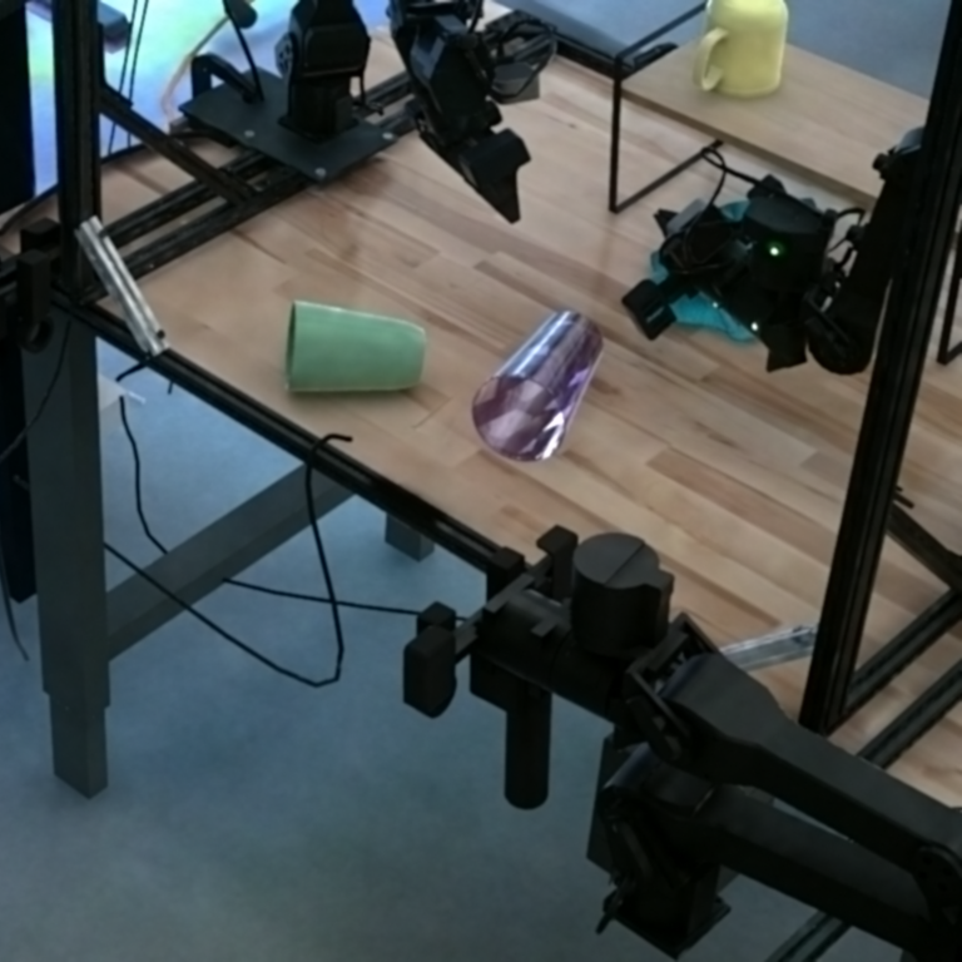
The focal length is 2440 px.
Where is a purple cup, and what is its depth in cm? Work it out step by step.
Location: (537, 387)
Edge pixels: (512, 355), (572, 417)
Size in the image = sqrt((572 - 512)^2 + (417 - 355)^2) = 86 px
Physical size: about 8.1 cm
Depth = focal length * physical size / size in the image = 2440 * 8.1 / 86 = 229.8 cm
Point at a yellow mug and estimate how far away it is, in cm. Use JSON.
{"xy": [750, 44], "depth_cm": 241.1}
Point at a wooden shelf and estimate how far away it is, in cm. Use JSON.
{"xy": [813, 94], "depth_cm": 245.6}
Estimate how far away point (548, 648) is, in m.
1.65
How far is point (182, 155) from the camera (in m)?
2.40
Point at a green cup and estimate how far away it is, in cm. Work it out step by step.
Location: (363, 361)
Edge pixels: (355, 312), (355, 389)
Size in the image = 389 - 312 = 77 px
Physical size: about 7.2 cm
Depth = focal length * physical size / size in the image = 2440 * 7.2 / 77 = 228.2 cm
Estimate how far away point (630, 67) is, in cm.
275.6
